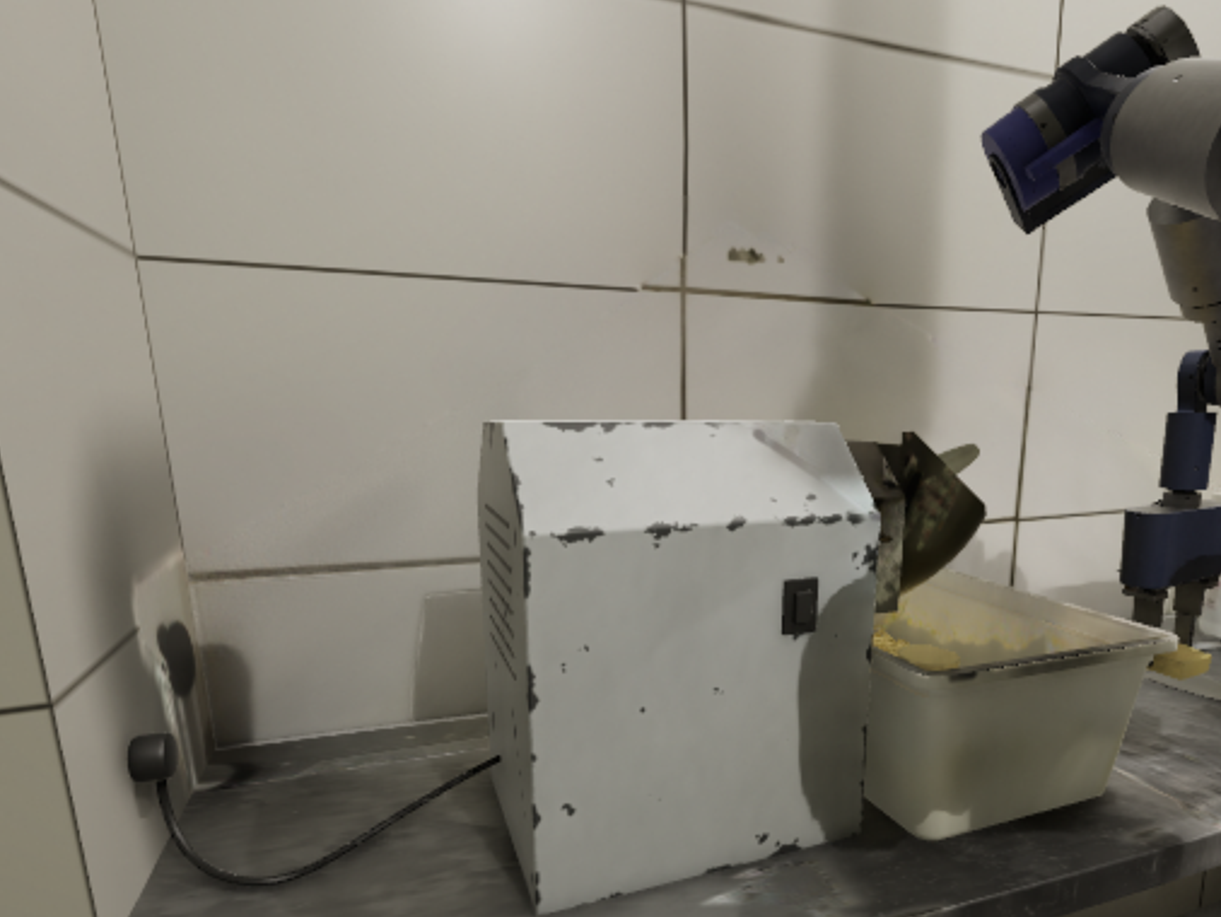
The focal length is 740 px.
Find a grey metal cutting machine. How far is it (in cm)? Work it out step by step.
Pixel: (705, 708)
Endpoints: (557, 419), (557, 911)
Size in pixels = 911 - 419 = 492 px
Actual size ~ 37.1 cm
Depth = focal length * actual size / size in pixels = 740 * 37.1 / 492 = 55.8 cm
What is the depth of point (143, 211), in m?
0.706
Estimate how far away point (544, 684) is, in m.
0.528
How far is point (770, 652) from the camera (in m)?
0.601
